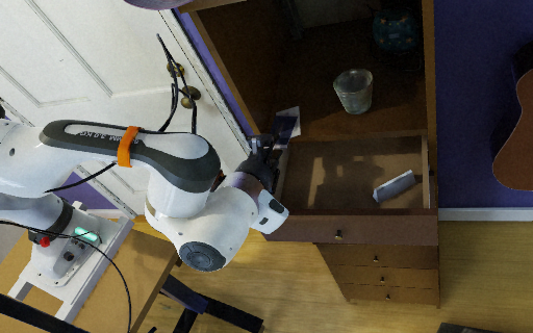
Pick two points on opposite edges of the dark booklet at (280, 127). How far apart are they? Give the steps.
Physical span ≈ 6.6 cm
Opposite edges: (270, 128), (299, 126)
Span in the image = √((299 − 270)² + (128 − 126)²) = 29 px
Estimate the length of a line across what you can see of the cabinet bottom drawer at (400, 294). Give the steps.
Physical span ≈ 35.2 cm
Opposite edges: (341, 291), (439, 297)
Span in the image = √((439 − 341)² + (297 − 291)²) = 98 px
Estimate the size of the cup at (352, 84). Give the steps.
Physical span ≈ 9.3 cm
Opposite edges: (352, 68), (352, 114)
Span in the image = 114 − 68 = 46 px
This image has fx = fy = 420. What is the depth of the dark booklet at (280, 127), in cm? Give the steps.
Depth = focal length × physical span ÷ span in the image = 420 × 6.6 ÷ 29 = 95.6 cm
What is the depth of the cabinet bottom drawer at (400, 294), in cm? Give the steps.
Depth = focal length × physical span ÷ span in the image = 420 × 35.2 ÷ 98 = 150.9 cm
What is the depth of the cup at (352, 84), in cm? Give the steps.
Depth = focal length × physical span ÷ span in the image = 420 × 9.3 ÷ 46 = 84.9 cm
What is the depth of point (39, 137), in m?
0.598
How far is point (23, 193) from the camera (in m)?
0.623
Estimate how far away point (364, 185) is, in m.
0.913
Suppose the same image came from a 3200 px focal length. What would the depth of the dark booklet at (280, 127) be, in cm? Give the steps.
Depth = focal length × physical span ÷ span in the image = 3200 × 6.6 ÷ 29 = 728.3 cm
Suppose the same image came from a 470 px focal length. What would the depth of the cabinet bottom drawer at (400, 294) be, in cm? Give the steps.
Depth = focal length × physical span ÷ span in the image = 470 × 35.2 ÷ 98 = 168.8 cm
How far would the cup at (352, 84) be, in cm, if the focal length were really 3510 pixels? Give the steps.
Depth = focal length × physical span ÷ span in the image = 3510 × 9.3 ÷ 46 = 709.6 cm
